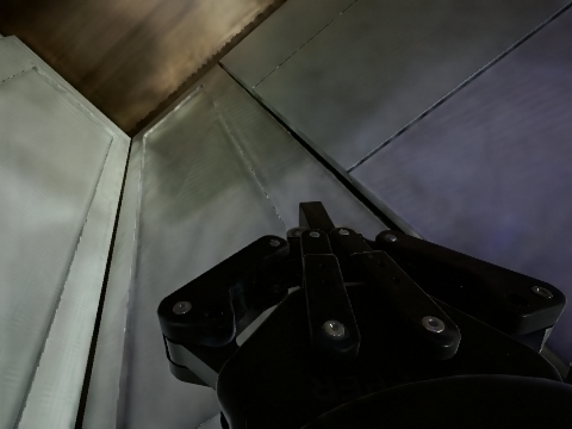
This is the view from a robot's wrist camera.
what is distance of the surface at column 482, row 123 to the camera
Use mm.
198
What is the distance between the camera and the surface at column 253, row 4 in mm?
752
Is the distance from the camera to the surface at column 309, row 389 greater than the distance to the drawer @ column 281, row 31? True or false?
false
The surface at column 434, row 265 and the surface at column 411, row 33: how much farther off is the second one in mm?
193
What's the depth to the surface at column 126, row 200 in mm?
465
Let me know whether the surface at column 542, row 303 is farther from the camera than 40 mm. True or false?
true
